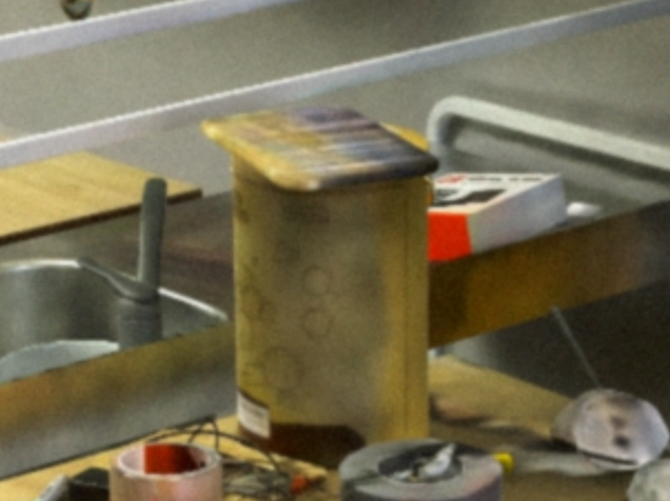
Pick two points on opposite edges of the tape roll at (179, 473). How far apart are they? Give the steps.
Real size: about 9.3 cm
Opposite edges: (111, 487), (222, 487)
Size in pixels = 222 - 111 = 111 px
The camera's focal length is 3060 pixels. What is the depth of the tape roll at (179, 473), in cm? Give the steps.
Depth = focal length * real size / size in pixels = 3060 * 9.3 / 111 = 256.4 cm
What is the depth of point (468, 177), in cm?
340.7
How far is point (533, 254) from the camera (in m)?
3.257
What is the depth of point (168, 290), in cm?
331.2
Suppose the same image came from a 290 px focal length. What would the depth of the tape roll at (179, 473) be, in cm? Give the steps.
Depth = focal length * real size / size in pixels = 290 * 9.3 / 111 = 24.3 cm
